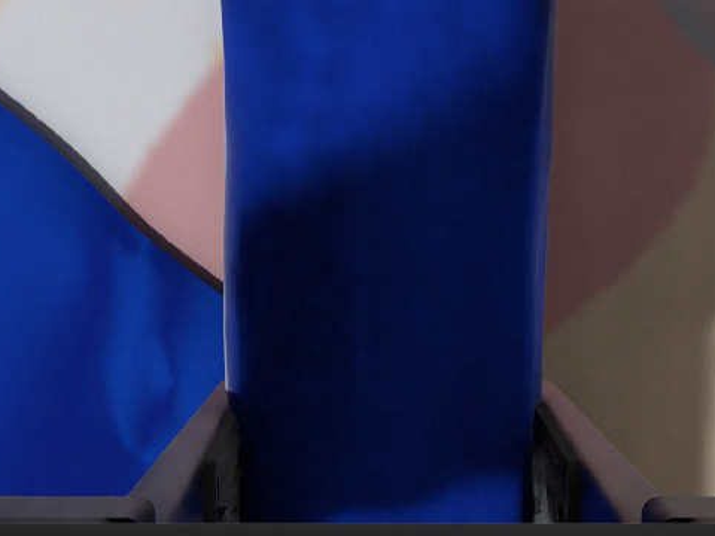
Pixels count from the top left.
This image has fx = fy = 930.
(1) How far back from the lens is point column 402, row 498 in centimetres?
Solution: Approximately 15.5 centimetres
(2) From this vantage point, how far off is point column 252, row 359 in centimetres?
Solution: Approximately 15.8 centimetres
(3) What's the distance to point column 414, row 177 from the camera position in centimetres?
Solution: Approximately 14.6 centimetres
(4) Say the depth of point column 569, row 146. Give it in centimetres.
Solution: Approximately 23.0 centimetres
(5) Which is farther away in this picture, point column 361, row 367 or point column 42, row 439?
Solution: Point column 42, row 439
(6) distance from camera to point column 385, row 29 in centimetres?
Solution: Approximately 14.2 centimetres
